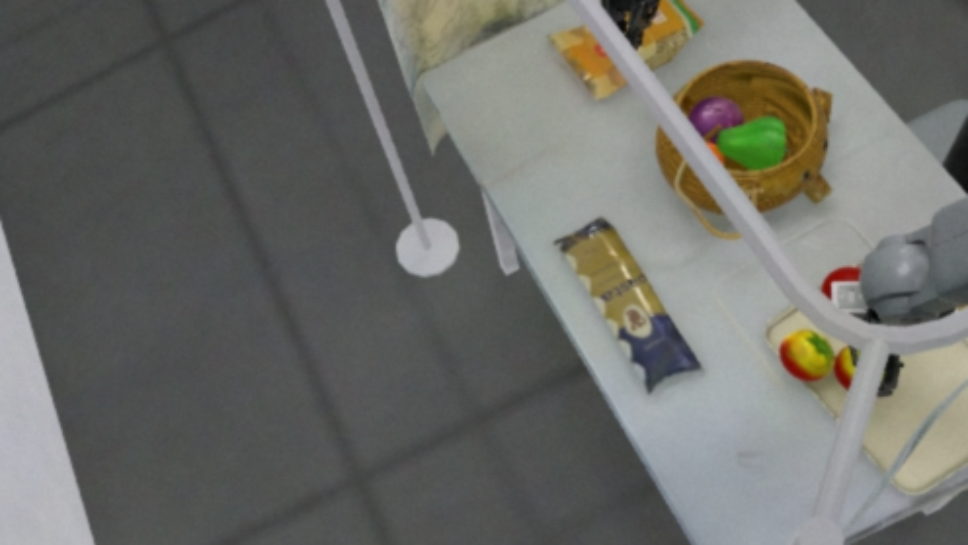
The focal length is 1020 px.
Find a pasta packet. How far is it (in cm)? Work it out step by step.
Pixel: (658, 352)
Edges: (579, 228), (673, 376)
Apparent size = √((673 - 579)² + (376 - 228)²) = 175 px
Real size ≈ 27.8 cm
Distance = focal length · real size / apparent size = 1020 · 27.8 / 175 = 162.0 cm
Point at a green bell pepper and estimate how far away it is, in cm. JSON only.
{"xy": [750, 137], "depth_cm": 154.7}
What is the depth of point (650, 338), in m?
1.52
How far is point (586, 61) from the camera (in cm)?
173.5
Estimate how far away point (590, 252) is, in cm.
159.6
